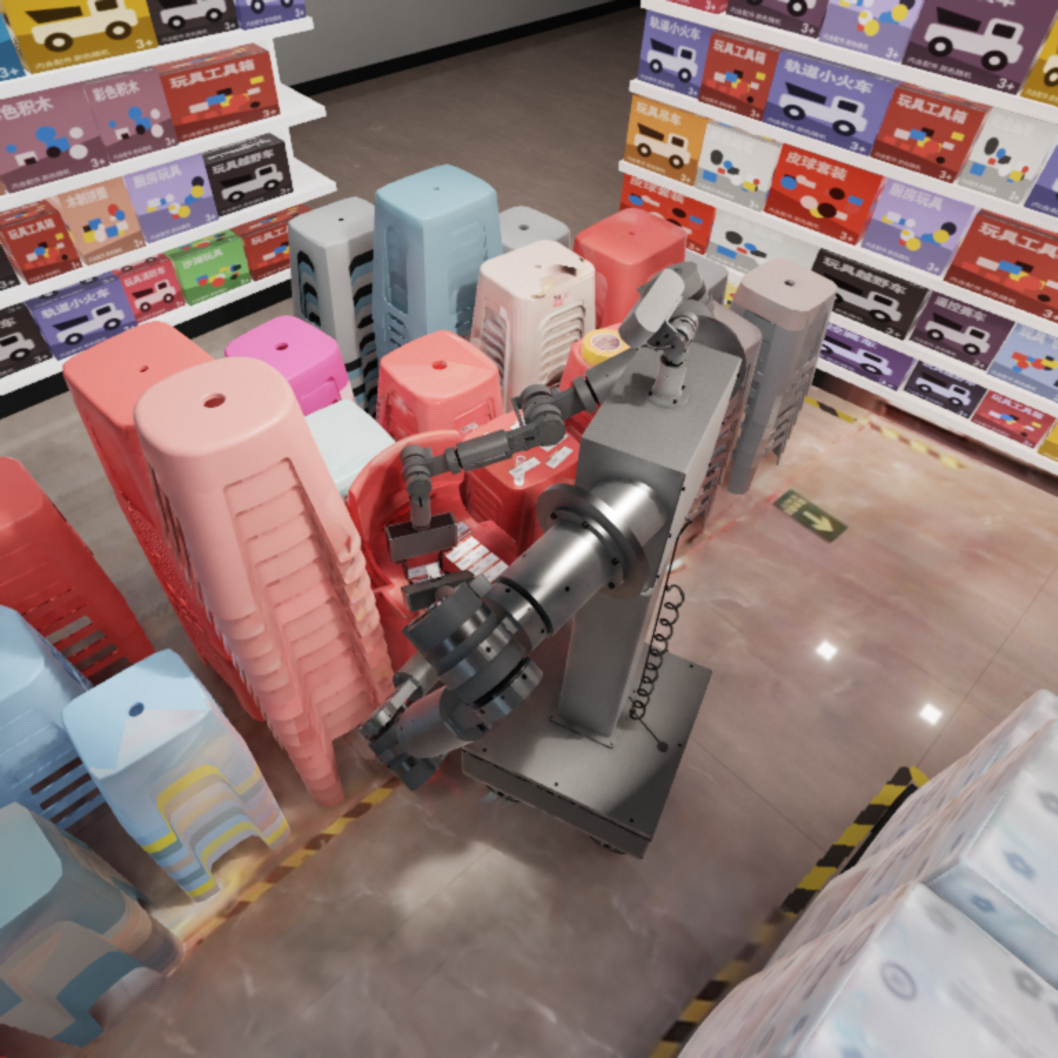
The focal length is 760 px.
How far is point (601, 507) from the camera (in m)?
1.10
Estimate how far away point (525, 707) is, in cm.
204.2
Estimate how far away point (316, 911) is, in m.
2.08
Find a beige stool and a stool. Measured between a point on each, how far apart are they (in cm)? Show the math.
Beige stool: at (517, 281), depth ≈ 223.7 cm
Stool: at (478, 379), depth ≈ 222.9 cm
Difference across the image ≈ 30.9 cm
Depth difference = 223.7 - 222.9 = 0.8 cm
Straight-line distance = √(difference across the image² + depth difference²) = √(30.9² + 0.8²) = 30.9 cm
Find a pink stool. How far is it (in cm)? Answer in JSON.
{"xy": [262, 481], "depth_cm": 137.3}
